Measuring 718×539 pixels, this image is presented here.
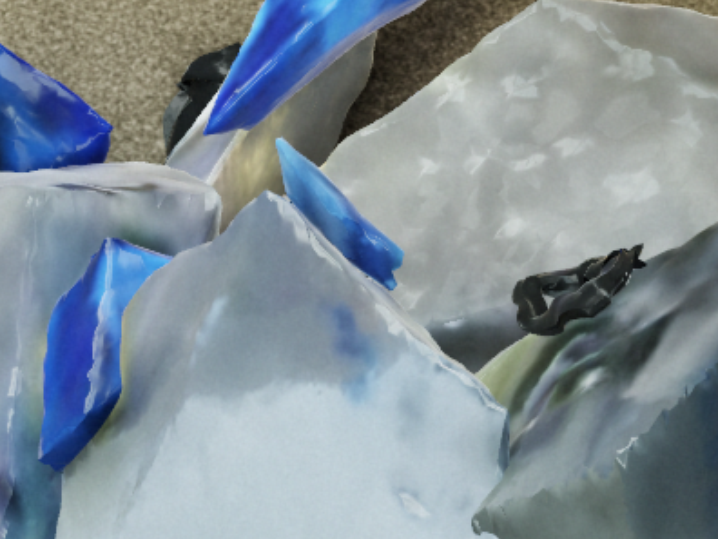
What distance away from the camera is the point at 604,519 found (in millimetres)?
1387

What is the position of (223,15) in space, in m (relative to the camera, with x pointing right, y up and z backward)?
(-0.053, 0.100, -1.762)

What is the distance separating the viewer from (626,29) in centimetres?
164.4

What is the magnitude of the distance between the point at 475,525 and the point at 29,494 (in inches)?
8.03

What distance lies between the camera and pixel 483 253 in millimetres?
1638

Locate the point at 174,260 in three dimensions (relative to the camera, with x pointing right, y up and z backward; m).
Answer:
(-0.062, 0.003, -1.504)

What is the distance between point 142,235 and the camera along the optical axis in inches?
62.50

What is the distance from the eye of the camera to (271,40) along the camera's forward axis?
5.429 feet

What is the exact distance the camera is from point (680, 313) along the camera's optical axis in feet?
4.65

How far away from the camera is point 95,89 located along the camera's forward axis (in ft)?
5.73

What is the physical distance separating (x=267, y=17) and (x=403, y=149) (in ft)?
0.23

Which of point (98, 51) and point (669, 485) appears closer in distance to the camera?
point (669, 485)

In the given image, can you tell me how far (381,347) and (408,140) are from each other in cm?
22.6

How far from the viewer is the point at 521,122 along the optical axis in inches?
64.62

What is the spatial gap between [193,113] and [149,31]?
4.8 cm

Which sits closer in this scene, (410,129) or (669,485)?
(669,485)

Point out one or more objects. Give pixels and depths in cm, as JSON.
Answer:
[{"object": "crumpled bag", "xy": [312, 460], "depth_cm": 144.8}]
